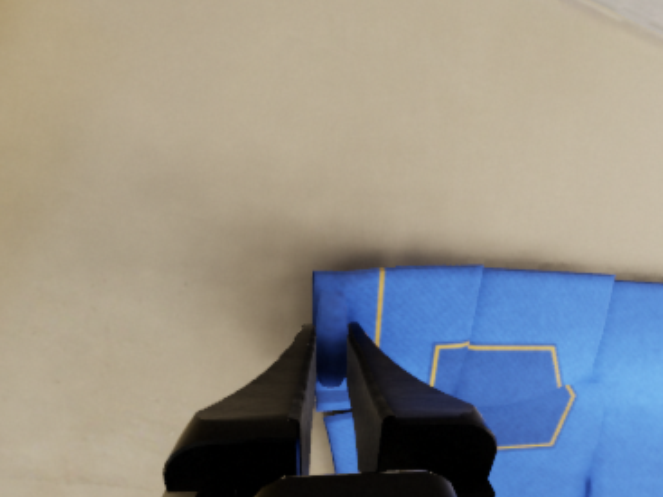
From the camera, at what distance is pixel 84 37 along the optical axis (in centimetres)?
18.1

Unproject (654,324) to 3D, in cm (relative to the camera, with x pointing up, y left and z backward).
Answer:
(-4.8, -19.5, -14.9)

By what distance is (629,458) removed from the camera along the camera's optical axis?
139 mm

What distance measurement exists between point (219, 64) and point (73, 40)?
0.081m

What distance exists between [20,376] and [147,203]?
0.121 metres

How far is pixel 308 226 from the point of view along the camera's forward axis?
6.69 inches

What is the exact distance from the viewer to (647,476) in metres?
0.137

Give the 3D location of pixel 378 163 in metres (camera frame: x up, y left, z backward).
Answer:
(0.049, -0.031, -0.177)

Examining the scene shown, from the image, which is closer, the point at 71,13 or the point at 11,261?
the point at 11,261

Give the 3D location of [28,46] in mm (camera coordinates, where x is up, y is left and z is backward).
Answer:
(109, 169, -179)

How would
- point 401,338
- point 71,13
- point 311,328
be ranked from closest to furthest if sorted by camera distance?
point 311,328 < point 401,338 < point 71,13

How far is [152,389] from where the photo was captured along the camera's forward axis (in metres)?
0.154

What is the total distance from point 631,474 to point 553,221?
0.525 feet

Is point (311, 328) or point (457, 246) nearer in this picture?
point (311, 328)

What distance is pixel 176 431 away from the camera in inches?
5.95

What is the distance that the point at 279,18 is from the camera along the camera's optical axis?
0.187 metres

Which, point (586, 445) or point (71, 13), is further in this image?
point (71, 13)

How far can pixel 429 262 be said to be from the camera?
6.66 inches

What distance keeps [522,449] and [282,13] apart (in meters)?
0.298

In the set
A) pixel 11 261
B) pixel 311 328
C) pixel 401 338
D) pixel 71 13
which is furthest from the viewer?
pixel 71 13

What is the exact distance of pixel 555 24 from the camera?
19.3cm

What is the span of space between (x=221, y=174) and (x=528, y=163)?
193mm

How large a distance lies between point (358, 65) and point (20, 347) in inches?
10.11
